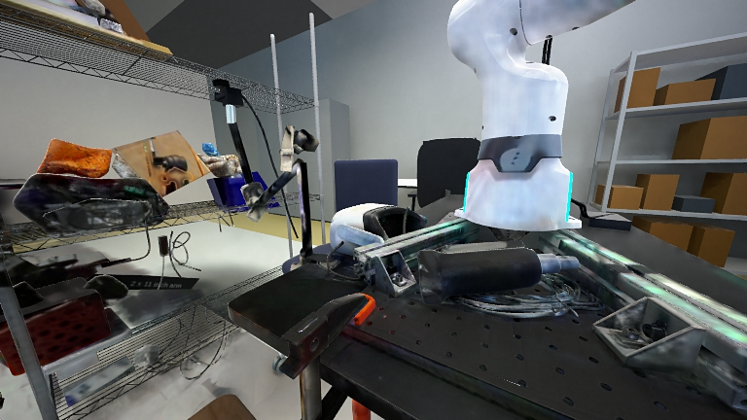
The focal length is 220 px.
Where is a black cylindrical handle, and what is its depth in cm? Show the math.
Pixel: (487, 261)
Edges: (419, 279), (553, 254)
Apparent span = √((553 - 419)² + (279 - 254)²) = 136 px
True span ≈ 14.3 cm
Distance = focal length · true span / apparent span = 220 · 14.3 / 136 = 23.1 cm
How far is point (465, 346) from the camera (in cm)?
18.9
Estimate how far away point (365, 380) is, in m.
0.172
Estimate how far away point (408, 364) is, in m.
0.187
